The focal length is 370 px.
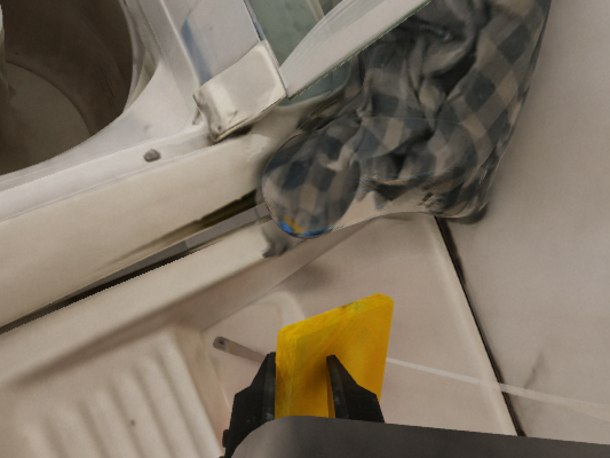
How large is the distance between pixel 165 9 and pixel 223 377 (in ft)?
1.476

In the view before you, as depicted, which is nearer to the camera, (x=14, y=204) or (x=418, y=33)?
(x=14, y=204)

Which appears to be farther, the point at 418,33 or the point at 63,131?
the point at 63,131

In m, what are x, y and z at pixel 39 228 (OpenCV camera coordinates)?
(-0.149, 0.000, 0.199)

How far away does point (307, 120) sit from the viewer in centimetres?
28.8

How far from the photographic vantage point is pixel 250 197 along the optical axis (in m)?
0.286

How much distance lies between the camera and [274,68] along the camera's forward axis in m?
0.231

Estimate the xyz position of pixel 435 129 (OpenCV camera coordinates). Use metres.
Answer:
(0.086, -0.066, 0.252)

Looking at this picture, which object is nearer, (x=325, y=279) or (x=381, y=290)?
(x=381, y=290)

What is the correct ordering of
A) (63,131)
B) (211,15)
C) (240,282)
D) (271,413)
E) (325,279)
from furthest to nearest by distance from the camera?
(63,131) → (325,279) → (240,282) → (211,15) → (271,413)

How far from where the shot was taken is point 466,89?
251 mm

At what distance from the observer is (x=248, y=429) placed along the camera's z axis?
0.107 meters

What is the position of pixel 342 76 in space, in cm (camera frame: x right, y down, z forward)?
(3.0, -12.5, 30.5)

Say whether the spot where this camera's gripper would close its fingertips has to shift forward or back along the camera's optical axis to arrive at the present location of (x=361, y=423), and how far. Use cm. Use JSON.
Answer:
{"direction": "back", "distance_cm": 13.4}

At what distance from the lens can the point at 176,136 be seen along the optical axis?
10.40 inches

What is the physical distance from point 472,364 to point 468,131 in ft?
0.909

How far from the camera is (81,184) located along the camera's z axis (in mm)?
227

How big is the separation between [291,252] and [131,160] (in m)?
0.168

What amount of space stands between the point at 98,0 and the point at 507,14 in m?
0.525

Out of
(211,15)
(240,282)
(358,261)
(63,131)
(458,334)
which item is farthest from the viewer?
(63,131)

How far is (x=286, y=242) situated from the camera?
334 mm

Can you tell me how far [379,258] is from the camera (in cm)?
44.2

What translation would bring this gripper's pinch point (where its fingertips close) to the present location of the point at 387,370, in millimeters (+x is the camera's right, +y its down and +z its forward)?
(114, 139, 355)

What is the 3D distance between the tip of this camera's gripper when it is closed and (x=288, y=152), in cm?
15.2

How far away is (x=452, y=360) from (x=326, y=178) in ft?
0.968

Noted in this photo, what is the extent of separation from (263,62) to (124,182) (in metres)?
0.116

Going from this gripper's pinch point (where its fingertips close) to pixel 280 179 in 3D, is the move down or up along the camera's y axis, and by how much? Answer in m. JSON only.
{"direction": "up", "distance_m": 0.090}
